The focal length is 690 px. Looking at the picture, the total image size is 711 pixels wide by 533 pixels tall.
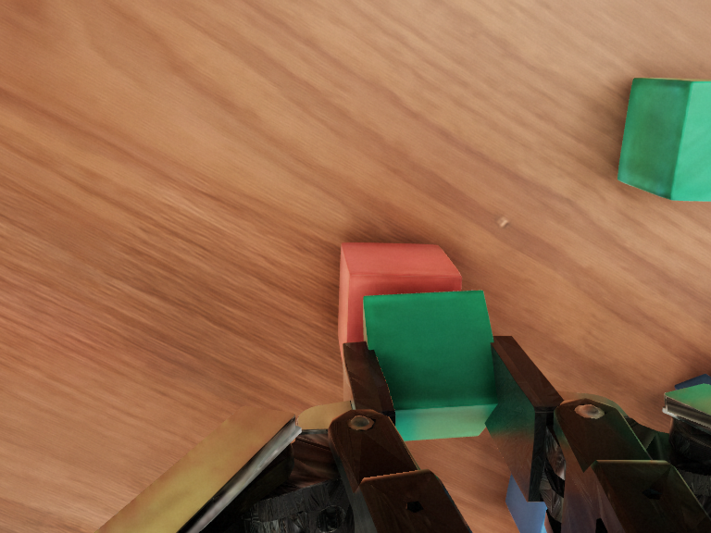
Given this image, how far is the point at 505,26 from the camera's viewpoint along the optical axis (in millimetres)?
188

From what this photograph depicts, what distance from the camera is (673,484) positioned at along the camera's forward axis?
0.320ft

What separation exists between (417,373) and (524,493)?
0.110 ft

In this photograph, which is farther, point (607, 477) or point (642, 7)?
point (642, 7)

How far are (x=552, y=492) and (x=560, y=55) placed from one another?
0.119m

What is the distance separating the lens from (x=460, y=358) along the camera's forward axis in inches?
6.26

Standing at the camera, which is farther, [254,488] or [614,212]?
[614,212]

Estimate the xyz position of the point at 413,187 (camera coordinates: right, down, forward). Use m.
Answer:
(0.016, -0.023, 0.198)

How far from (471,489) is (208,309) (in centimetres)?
10.5

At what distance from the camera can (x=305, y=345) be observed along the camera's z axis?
20.9 cm

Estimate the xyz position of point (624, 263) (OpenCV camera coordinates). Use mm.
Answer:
(80, -1, 211)

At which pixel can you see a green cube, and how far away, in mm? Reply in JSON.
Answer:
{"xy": [694, 150], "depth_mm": 171}

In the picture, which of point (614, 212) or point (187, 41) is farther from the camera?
point (614, 212)

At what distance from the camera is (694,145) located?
17.0cm

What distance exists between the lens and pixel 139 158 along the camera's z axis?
18.9 centimetres

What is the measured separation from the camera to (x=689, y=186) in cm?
17.3

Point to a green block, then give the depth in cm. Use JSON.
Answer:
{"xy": [412, 333], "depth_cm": 16.1}

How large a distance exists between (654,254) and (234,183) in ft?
0.413

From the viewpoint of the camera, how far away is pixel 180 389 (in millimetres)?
210
